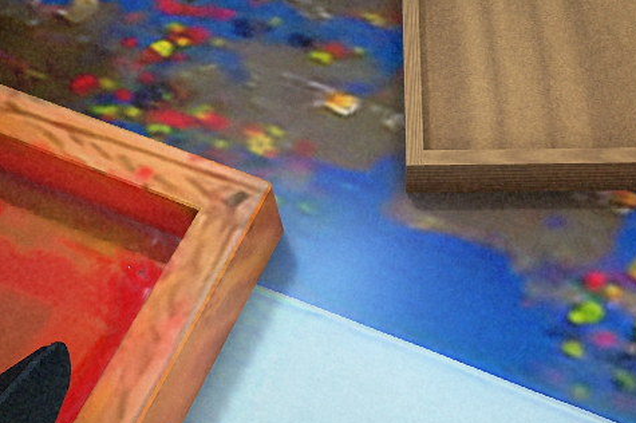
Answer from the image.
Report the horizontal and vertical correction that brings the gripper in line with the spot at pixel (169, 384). 82 mm left; 119 mm down
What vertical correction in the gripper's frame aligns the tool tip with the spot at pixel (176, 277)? 89 mm down
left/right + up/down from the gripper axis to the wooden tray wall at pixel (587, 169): 92 mm right; 71 mm down
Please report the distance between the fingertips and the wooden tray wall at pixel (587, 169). ~258 mm
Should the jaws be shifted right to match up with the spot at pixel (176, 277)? Nope
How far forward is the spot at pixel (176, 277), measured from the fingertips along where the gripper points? ~163 mm
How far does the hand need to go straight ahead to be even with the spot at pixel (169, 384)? ~134 mm
